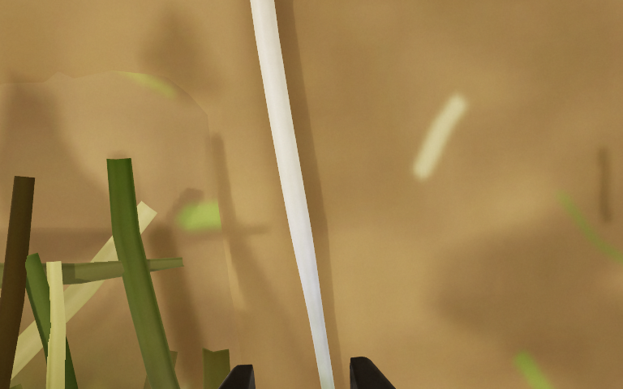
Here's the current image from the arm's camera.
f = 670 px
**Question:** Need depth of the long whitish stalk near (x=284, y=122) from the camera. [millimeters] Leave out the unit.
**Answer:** 137

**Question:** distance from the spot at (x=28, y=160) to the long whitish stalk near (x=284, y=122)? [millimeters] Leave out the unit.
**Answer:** 56

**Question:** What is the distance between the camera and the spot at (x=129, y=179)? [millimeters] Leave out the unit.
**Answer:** 129

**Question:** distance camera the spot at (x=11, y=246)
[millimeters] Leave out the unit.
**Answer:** 128

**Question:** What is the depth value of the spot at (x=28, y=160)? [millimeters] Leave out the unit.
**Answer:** 143

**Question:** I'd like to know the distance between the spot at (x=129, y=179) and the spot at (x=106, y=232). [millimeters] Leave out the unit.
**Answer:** 22

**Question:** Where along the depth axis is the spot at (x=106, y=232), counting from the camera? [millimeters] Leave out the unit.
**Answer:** 146

